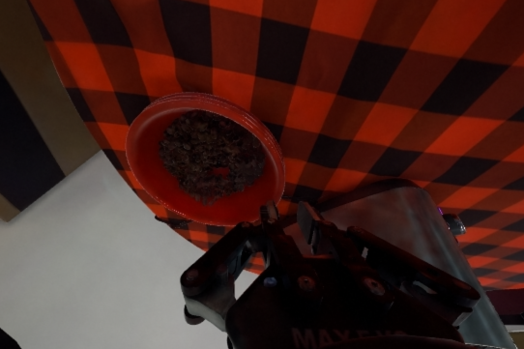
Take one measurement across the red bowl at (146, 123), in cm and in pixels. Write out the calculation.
True size ≈ 15.2 cm
Opposite edges: (130, 125), (280, 200)
Apparent size = √((280 - 130)² + (200 - 125)²) = 168 px
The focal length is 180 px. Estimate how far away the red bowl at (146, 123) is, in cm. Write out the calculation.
Depth = focal length × true size / apparent size = 180 × 15.2 / 168 = 16.3 cm
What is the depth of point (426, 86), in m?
0.157
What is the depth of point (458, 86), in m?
0.154
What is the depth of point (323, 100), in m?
0.177
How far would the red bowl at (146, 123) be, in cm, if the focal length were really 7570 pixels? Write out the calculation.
Depth = focal length × true size / apparent size = 7570 × 15.2 / 168 = 684.9 cm
